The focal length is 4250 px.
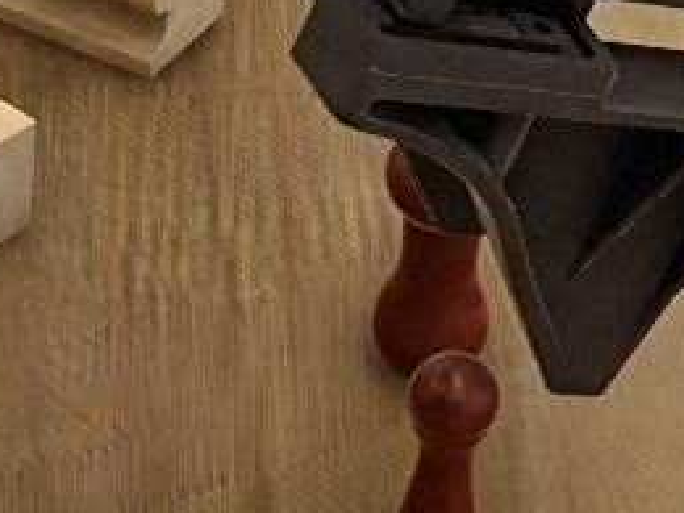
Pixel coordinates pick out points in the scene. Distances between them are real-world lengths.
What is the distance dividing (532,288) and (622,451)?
0.512 feet

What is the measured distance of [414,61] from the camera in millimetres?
678

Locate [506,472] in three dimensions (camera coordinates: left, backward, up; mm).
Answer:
(-34, -892, -45)

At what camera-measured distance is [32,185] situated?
952 millimetres

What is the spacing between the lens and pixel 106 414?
0.895m

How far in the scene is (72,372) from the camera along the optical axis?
35.61 inches

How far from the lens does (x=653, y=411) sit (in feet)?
2.987

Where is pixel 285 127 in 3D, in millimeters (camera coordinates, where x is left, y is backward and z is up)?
(13, -976, 30)

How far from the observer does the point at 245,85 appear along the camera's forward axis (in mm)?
987

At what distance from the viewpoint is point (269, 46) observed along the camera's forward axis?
3.280 feet

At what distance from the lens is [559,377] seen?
30.46 inches

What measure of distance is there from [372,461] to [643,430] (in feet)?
0.197

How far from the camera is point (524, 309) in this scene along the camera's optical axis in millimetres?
754

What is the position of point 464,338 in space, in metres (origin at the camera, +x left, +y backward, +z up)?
(-0.026, -0.904, -0.017)
